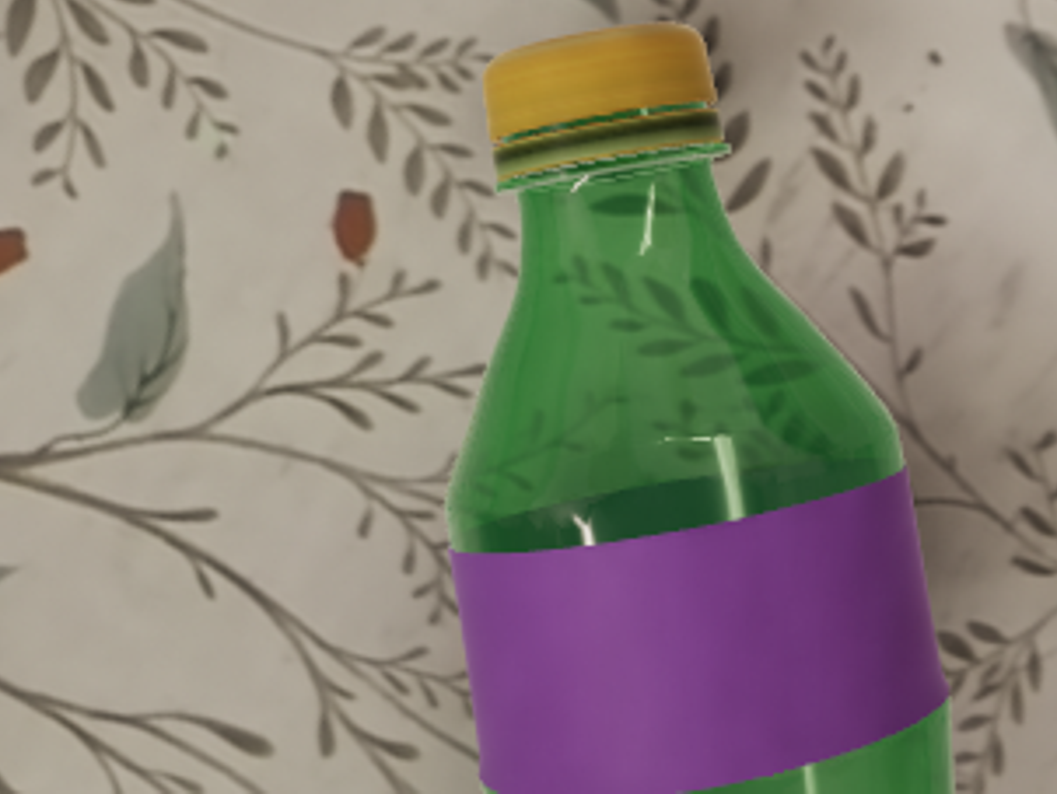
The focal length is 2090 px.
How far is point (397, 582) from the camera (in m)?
0.300
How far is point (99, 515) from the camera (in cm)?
29.5
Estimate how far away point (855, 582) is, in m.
0.252
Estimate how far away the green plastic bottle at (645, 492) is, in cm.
26.2
